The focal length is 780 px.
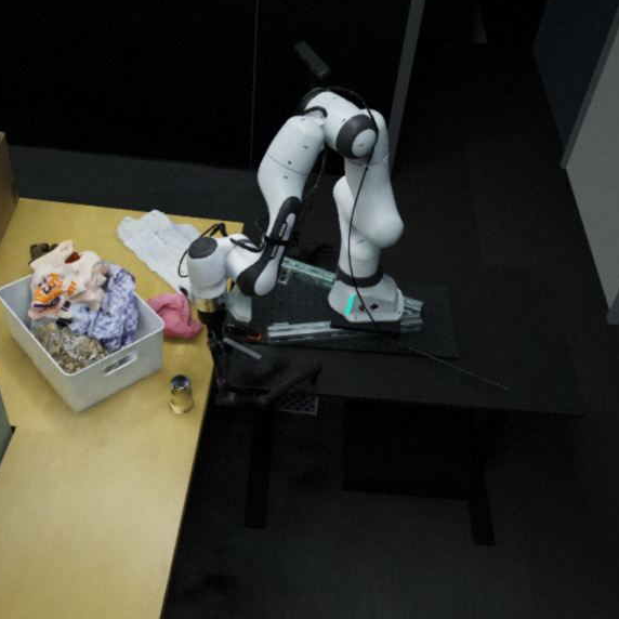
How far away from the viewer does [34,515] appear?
1.79m

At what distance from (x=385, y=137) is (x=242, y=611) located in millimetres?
1510

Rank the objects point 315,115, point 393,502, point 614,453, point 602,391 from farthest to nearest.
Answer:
point 602,391
point 614,453
point 393,502
point 315,115

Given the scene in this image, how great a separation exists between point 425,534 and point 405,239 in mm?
1584

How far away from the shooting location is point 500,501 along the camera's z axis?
2.78 metres

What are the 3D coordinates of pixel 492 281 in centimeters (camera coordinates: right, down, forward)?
(59.5, -9.0, 251.6)

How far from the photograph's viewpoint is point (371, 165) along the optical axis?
74.12 inches

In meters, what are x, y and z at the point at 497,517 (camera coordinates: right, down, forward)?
(0.659, 0.731, 2.735)

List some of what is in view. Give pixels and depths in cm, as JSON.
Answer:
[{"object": "steel cup", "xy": [185, 398], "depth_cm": 199.7}, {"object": "white storage box", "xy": [145, 364], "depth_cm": 206.2}, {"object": "light peach cloth", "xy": [86, 278], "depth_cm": 204.9}]

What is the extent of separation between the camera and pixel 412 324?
2272 mm

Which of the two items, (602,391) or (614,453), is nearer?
(614,453)

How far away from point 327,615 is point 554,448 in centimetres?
111.4

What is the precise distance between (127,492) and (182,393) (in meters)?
0.28

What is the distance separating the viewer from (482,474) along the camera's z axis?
9.275ft

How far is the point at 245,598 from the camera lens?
2450 millimetres

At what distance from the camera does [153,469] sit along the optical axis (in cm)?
190.2

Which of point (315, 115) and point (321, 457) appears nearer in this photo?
point (315, 115)

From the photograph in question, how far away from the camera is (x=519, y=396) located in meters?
2.18
